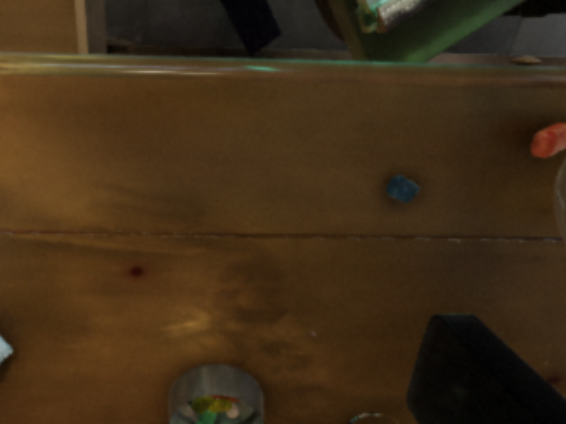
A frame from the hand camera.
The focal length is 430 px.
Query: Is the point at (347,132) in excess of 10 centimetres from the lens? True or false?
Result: True
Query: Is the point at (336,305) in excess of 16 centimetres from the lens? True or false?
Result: True
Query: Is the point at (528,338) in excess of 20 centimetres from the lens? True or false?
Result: True
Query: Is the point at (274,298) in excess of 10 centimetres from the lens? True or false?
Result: True
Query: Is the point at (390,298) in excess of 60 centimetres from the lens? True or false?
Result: False
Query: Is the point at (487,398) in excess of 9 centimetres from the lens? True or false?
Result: False
